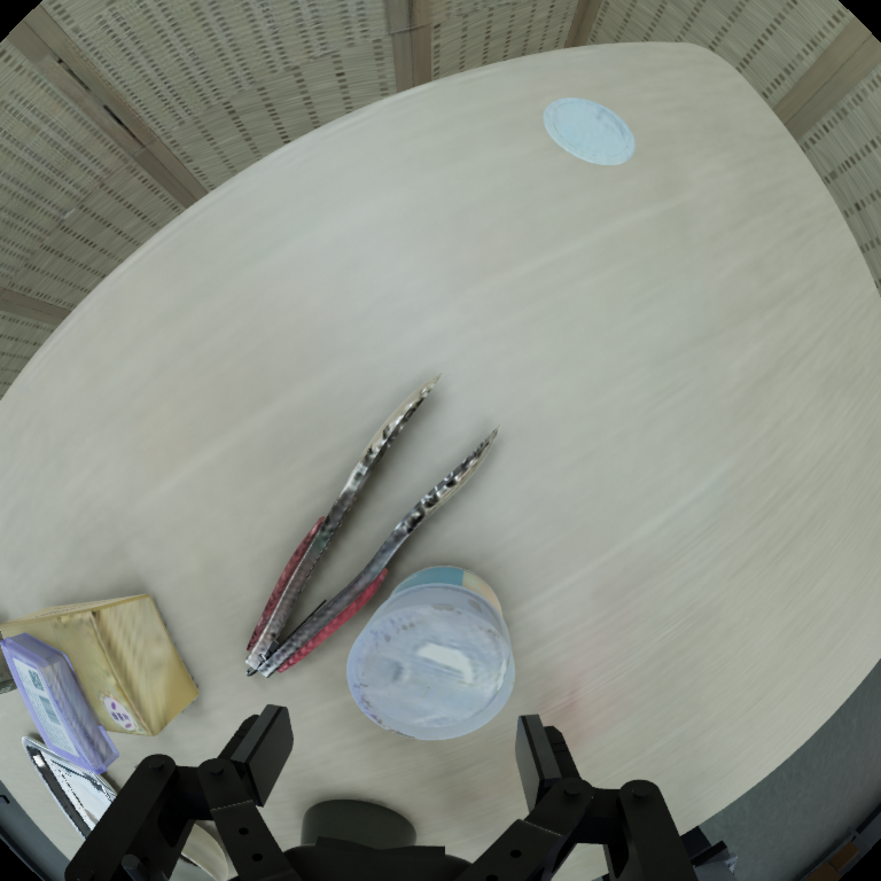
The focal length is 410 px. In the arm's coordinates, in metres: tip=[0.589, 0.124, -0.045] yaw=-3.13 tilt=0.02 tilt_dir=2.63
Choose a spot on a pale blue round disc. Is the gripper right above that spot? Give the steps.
Pale blue round disc: pixel (579, 137)
Where the gripper would land: (405, 693)
Error right in the image ≈ 0.122 m
Error up in the image ≈ 0.339 m
Image right, in the arm's axes = (cos(yaw), sin(yaw)) = (cos(-3.13), sin(-3.13)) = (-1.000, -0.012)
Image up, in the arm's axes = (-sin(yaw), cos(yaw)) = (0.012, -1.000)
Move = error right × image right + error up × image up = 0.122 × (-1.000, -0.012) + 0.339 × (0.012, -1.000) = (-0.118, -0.340) m
Goal = tip + move = (0.589, 0.124) + (-0.118, -0.340) = (0.471, -0.216) m
Length of the move = √((-0.118)² + (-0.340)²) = 0.360 m
Lined up (within 0.02 m)? 0.360 ≥ 0.02, so no
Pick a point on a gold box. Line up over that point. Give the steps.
Gold box: pixel (110, 648)
Where the gripper would land: (405, 693)
Error right in the image ≈ -0.187 m
Error up in the image ≈ -0.018 m (measured in the arm's xy plane; from this camera angle, the point appears above the landing spot)
Image right, in the arm's axes = (cos(yaw), sin(yaw)) = (cos(-3.13), sin(-3.13)) = (-1.000, -0.012)
Image up, in the arm's axes = (-sin(yaw), cos(yaw)) = (0.012, -1.000)
Move = error right × image right + error up × image up = -0.187 × (-1.000, -0.012) + (-0.018) × (0.012, -1.000) = (0.187, 0.020) m
Goal = tip + move = (0.589, 0.124) + (0.187, 0.020) = (0.776, 0.144) m
Length of the move = √(0.187² + 0.020²) = 0.188 m
Lined up before the move (within 0.02 m)? 0.188 ≥ 0.02, so no
